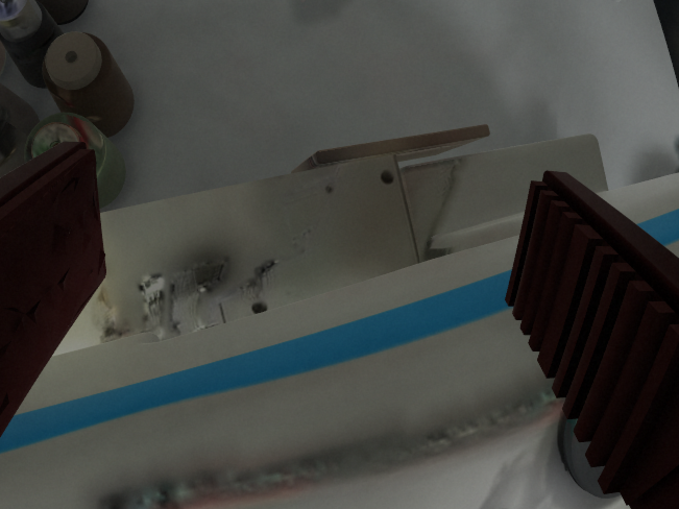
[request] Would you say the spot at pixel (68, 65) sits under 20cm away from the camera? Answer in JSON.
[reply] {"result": false}
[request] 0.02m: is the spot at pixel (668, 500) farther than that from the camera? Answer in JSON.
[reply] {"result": true}
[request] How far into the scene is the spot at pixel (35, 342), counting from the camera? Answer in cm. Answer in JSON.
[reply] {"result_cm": 5.8}
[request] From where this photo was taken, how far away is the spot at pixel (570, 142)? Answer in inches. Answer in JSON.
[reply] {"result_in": 14.7}
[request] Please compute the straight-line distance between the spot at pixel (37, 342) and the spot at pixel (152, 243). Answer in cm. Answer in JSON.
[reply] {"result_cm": 25.0}
